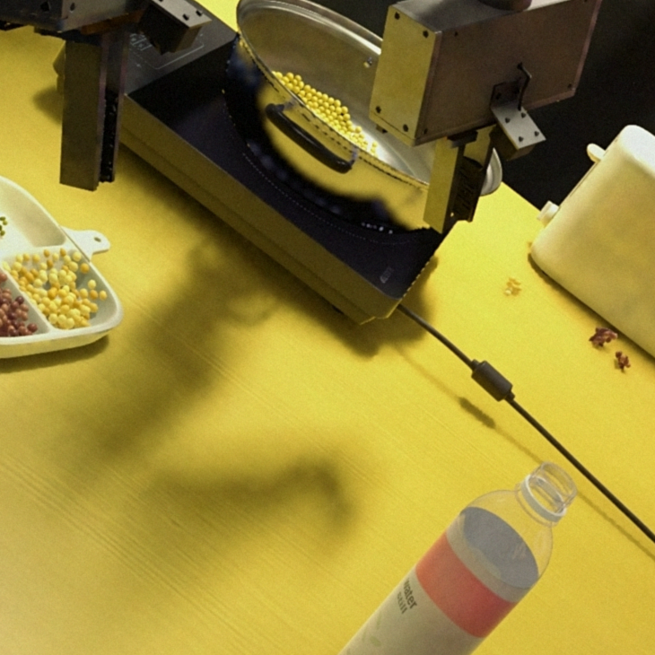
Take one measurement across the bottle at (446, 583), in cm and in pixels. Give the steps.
True size ≈ 5.8 cm
Opposite edges: (419, 560), (496, 627)
Apparent size = sqrt((496 - 419)^2 + (627 - 560)^2) = 102 px
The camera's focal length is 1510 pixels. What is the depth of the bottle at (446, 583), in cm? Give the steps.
Distance = focal length * true size / apparent size = 1510 * 5.8 / 102 = 85.9 cm
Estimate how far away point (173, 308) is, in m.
1.141
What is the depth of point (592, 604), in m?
1.169
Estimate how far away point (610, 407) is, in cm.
147.5
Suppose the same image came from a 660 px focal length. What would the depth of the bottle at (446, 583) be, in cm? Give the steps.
Distance = focal length * true size / apparent size = 660 * 5.8 / 102 = 37.5 cm
